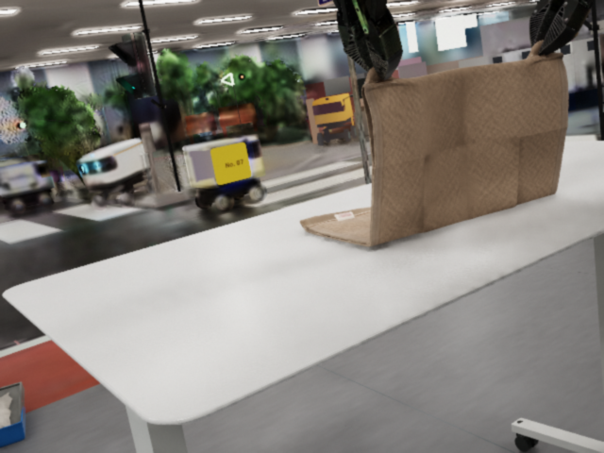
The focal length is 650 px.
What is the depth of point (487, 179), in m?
0.900
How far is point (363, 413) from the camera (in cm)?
201.3
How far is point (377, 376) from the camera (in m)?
2.250
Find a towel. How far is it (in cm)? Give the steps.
Position in the image: (422, 177)
Endpoints: (422, 75), (446, 226)
Apparent size = √((446 − 422)² + (226 − 75)²) = 153 px
Physical size ≈ 20.6 cm
Depth = focal length × physical size / apparent size = 650 × 20.6 / 153 = 87.5 cm
